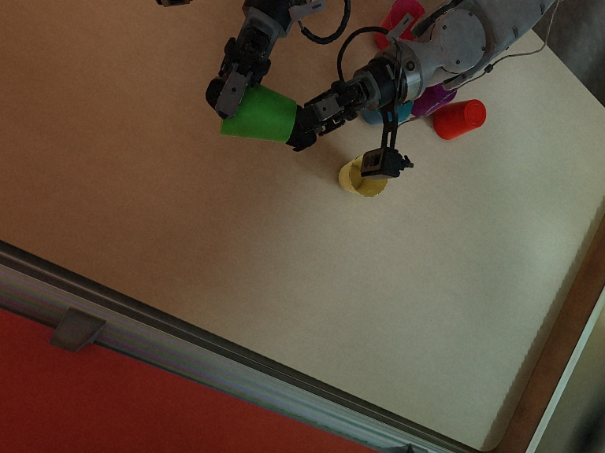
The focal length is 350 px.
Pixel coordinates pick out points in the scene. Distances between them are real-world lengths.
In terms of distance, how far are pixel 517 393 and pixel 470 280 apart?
335 mm

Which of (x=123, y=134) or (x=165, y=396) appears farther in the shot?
(x=123, y=134)

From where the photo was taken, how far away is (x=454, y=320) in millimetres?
772

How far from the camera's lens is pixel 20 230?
554 mm

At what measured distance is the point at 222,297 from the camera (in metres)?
0.64

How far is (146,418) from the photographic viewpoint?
1.395ft

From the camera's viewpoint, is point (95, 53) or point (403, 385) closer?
point (95, 53)

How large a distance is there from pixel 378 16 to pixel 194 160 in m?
0.44

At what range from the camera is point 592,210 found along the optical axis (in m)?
0.86

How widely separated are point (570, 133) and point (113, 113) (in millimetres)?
979

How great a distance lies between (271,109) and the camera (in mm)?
410

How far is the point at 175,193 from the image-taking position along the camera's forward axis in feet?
1.98

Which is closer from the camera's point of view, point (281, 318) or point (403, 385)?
point (281, 318)

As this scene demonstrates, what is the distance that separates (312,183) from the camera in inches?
26.09

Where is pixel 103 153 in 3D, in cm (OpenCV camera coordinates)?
(-30.9, -11.4, 57.3)

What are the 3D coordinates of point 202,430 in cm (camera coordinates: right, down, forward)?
(-12.6, 25.8, 45.5)

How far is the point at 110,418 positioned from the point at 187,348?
0.624ft

